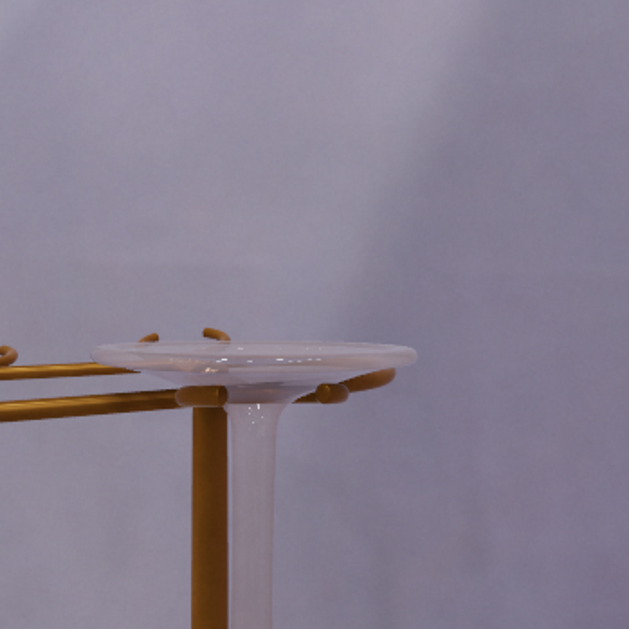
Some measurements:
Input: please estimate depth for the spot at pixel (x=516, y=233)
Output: 33.2 cm
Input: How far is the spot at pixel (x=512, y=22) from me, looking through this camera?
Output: 32.1 cm
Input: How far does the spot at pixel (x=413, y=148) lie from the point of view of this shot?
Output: 34.4 cm
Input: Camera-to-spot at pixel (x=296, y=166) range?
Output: 36.7 cm
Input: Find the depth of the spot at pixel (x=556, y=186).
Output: 32.4 cm
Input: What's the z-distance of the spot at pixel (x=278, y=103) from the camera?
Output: 36.7 cm
